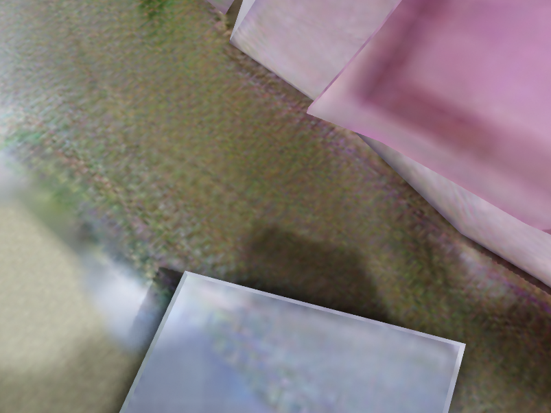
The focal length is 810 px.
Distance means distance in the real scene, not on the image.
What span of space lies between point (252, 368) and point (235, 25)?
82 mm

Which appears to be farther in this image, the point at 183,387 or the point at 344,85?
the point at 183,387

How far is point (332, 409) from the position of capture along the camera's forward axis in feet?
0.419

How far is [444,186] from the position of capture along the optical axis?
154mm

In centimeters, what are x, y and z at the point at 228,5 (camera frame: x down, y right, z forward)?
(-3.8, -0.9, 15.4)

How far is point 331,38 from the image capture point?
0.493 ft

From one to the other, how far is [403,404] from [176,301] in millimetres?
41

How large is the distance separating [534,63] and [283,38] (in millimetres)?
89

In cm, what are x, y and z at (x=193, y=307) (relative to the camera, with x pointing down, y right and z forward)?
(1.7, -1.4, 13.4)

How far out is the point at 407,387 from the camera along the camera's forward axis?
13.0 centimetres

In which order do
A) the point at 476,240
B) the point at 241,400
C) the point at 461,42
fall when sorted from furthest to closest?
1. the point at 476,240
2. the point at 241,400
3. the point at 461,42

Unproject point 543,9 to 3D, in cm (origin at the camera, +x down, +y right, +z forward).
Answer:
(-1.7, 2.3, 6.9)

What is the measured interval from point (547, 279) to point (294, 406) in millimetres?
55

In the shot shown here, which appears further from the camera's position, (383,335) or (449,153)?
(383,335)

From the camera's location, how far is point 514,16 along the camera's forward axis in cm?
7.1

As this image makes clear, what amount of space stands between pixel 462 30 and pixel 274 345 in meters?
0.071

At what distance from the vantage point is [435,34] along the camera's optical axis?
0.077 metres

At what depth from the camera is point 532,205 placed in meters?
0.087

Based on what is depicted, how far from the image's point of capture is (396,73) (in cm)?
8.3

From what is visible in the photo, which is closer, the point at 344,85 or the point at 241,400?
the point at 344,85

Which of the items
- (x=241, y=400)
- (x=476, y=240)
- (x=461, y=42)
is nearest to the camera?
(x=461, y=42)

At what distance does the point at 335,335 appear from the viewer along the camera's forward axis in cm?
13.4

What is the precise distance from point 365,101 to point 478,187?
1.6 cm
